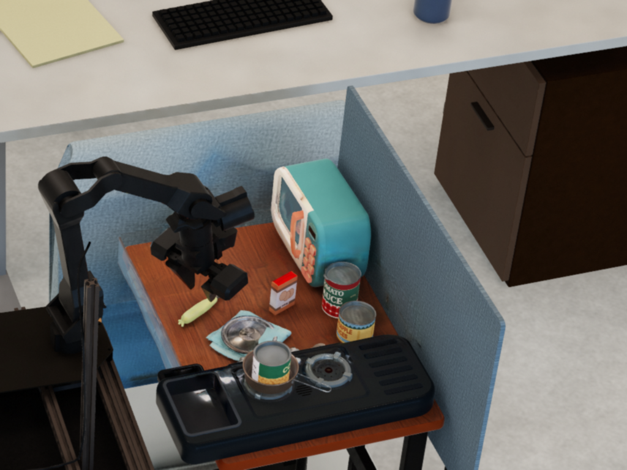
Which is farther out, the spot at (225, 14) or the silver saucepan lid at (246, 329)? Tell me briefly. That's the spot at (225, 14).
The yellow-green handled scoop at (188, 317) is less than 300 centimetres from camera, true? No
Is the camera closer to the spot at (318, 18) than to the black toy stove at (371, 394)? No
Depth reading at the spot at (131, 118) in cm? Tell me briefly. Depth: 449 centimetres.
